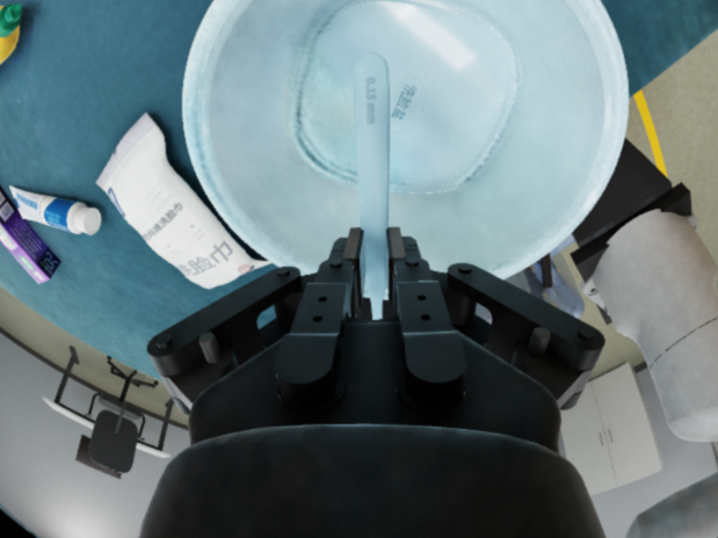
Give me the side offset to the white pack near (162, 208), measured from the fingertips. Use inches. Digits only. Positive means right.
-7.5
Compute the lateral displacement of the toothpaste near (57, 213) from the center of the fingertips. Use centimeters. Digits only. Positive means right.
-36.9
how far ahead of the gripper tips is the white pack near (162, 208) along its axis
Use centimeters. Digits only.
10.1
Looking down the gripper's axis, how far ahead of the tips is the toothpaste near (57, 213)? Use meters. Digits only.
0.106
